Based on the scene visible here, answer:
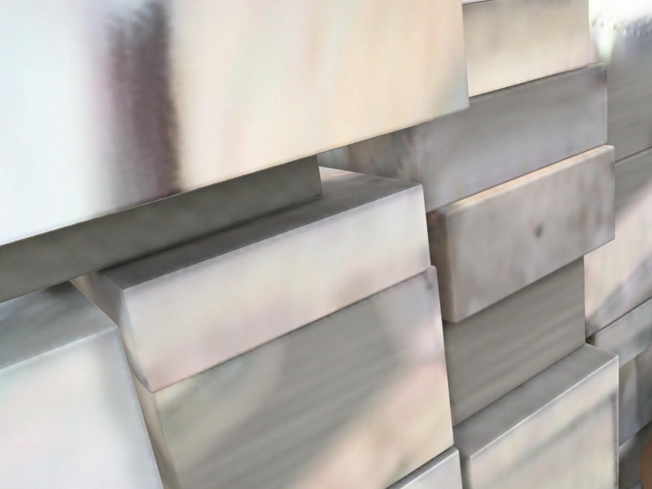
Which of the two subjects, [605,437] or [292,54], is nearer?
[292,54]

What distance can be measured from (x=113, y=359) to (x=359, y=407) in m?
0.07

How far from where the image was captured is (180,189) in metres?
0.10

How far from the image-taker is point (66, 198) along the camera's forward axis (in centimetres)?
9.3

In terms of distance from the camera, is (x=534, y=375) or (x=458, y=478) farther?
(x=534, y=375)

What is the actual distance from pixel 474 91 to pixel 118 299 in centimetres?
11.0

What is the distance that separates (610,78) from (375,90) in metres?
0.15

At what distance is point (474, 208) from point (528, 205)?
0.96 inches

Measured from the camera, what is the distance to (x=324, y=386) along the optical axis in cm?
15.8

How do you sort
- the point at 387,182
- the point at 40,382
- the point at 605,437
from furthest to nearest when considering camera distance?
1. the point at 605,437
2. the point at 387,182
3. the point at 40,382

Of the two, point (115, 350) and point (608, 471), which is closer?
point (115, 350)

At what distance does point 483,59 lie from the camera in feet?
0.58

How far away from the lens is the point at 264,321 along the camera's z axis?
142 millimetres

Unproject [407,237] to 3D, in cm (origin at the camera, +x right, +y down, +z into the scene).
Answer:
(2.1, -0.2, 16.3)

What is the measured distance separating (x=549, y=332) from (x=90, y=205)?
0.593ft

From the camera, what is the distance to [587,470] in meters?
0.24

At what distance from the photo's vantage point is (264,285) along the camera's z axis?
0.14 meters

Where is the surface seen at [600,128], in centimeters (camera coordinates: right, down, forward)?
(9.2, -3.9, 21.3)

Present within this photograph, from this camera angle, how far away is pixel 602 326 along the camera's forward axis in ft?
0.86

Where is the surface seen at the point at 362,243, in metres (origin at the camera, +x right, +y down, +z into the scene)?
(0.009, 0.000, 0.154)

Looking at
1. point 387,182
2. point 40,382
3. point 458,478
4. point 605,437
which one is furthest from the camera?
point 605,437

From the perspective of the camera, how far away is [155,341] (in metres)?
0.13

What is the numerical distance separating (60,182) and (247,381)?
6.9 centimetres
